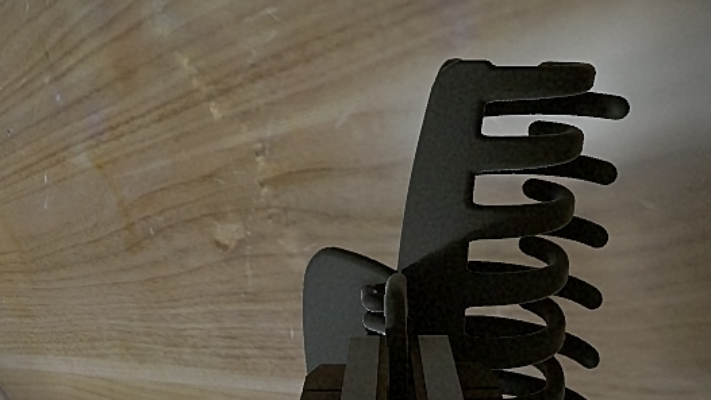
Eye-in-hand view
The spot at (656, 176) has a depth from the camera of 22 centimetres.
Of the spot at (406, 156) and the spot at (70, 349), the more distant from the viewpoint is the spot at (70, 349).
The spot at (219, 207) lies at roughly 36 centimetres from the camera.
